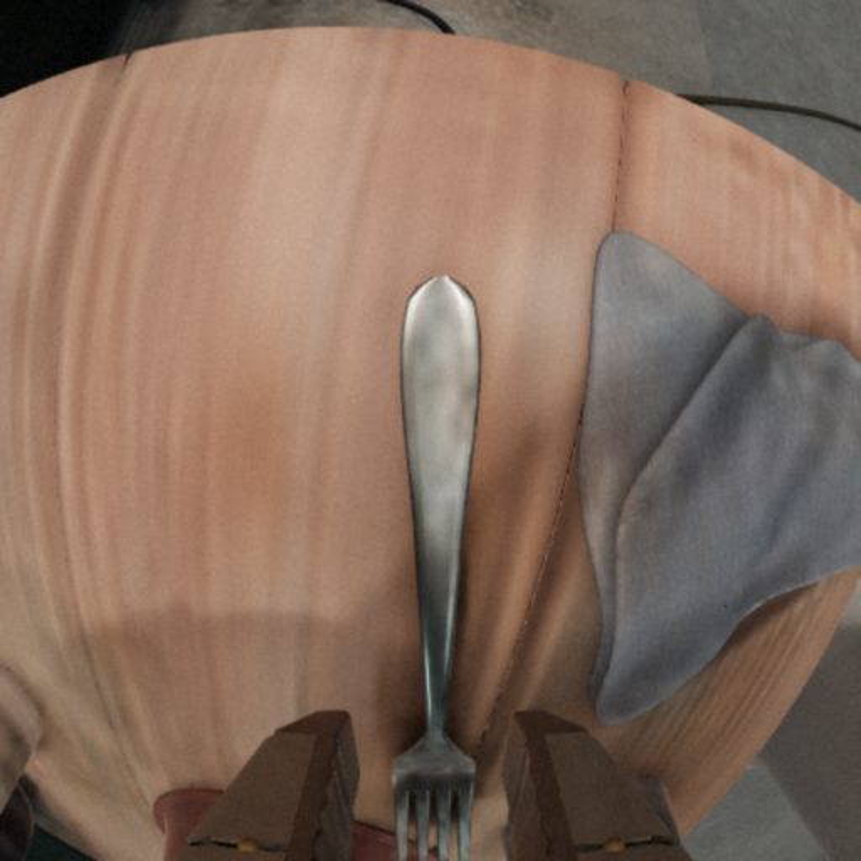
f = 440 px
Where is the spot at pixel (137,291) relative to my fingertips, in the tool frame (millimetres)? Move 76 millimetres left, 102 millimetres up and 30 millimetres forward.
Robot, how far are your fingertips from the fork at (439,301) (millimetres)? About 97 millimetres from the fork at (439,301).
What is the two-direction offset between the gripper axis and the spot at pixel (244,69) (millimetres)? You'd move 49 millimetres left and 162 millimetres up.
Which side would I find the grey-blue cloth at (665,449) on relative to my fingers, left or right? Confirmed: right.
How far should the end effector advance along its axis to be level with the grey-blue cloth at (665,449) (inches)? I'd say 0.8 inches.
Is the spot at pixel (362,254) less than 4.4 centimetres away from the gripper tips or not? nope
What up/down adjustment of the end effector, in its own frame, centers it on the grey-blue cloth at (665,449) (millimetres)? It's 62 millimetres up.
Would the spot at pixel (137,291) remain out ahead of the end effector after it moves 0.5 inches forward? yep
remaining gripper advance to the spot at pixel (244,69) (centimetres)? That'd be 2.9 centimetres.
